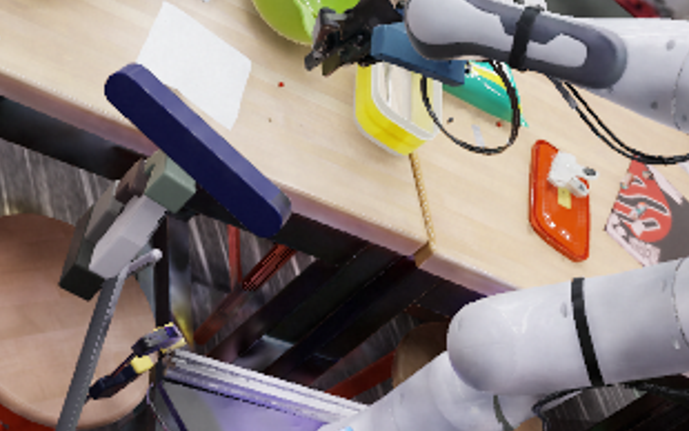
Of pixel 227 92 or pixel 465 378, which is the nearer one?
pixel 465 378

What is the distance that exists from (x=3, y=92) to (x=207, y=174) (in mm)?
534

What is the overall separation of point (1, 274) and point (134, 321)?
202 mm

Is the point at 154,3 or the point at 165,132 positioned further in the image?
the point at 154,3

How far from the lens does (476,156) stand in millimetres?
1932

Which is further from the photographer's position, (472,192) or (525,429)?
(525,429)

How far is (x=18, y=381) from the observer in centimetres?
153.8

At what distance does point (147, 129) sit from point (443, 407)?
0.633 metres

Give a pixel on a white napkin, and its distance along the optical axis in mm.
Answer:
[212,76], 1613 mm

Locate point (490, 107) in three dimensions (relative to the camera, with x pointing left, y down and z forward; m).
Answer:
(-0.227, -0.171, 2.006)

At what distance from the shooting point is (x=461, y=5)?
1330mm

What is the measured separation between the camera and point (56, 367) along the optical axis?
1587 millimetres

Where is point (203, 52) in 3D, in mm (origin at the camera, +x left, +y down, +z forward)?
(185, -214, 1631)

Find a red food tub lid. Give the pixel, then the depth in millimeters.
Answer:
(545, 209), 1945 millimeters

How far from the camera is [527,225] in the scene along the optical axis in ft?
6.264

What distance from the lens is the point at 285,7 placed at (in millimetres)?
1691

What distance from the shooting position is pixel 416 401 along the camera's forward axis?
1.479m

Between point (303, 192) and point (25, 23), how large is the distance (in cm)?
40.7

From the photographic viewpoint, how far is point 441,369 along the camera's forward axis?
147.4cm
